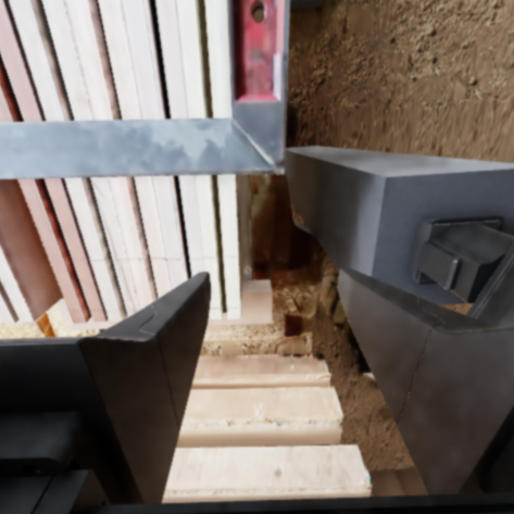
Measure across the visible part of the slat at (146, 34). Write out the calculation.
Real size ≈ 3.6 cm
Edge pixels: (127, 36), (179, 31)
Size in the image = √((179 − 127)² + (36 − 31)²) = 52 px
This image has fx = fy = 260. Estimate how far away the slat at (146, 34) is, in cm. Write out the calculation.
Depth = focal length × real size / size in the image = 260 × 3.6 / 52 = 18.0 cm
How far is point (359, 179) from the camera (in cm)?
28.4
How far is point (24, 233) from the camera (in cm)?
27.1
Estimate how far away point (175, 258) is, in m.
0.25
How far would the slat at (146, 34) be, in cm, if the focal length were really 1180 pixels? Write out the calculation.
Depth = focal length × real size / size in the image = 1180 × 3.6 / 52 = 81.7 cm
